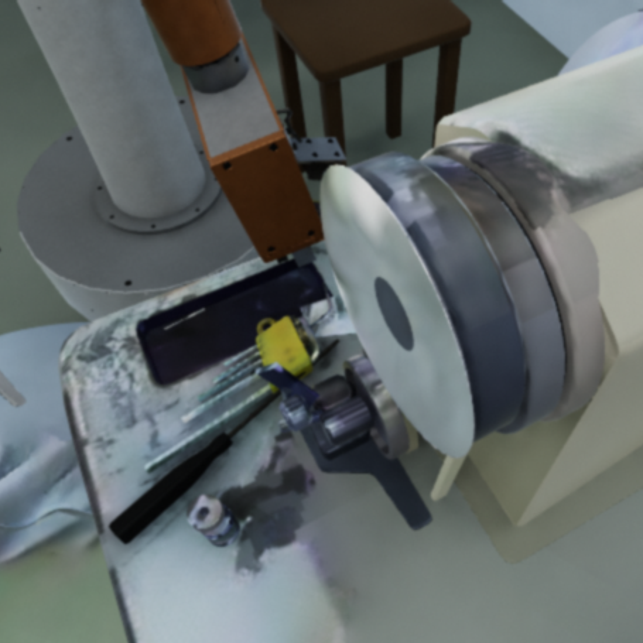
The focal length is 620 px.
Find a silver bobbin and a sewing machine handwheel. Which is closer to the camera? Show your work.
Silver bobbin: at (211, 522), depth ≈ 38.7 cm
Sewing machine handwheel: at (403, 269), depth ≈ 21.3 cm
Depths: 21.3 < 38.7
Closer to the camera: sewing machine handwheel
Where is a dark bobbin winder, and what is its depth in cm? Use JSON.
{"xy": [358, 440], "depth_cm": 44.0}
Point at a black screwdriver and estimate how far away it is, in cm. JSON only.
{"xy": [154, 509], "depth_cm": 41.3}
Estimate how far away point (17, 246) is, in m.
1.59
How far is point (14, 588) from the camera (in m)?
1.15
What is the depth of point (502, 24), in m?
2.10
